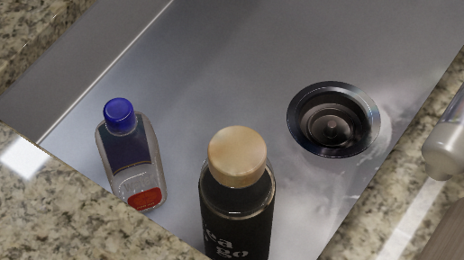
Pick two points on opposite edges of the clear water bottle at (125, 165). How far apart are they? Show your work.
Physical size ≈ 6.1 cm
Endpoints: (105, 172), (160, 154)
Size in the image = √((160 − 105)² + (172 − 154)²) = 58 px
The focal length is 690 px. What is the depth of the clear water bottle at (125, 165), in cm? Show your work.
Depth = focal length × physical size / size in the image = 690 × 6.1 / 58 = 72.6 cm
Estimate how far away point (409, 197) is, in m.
0.610
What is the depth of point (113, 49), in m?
0.917
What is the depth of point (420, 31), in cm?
91.4
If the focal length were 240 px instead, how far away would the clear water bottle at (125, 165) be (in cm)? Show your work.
Depth = focal length × physical size / size in the image = 240 × 6.1 / 58 = 25.2 cm
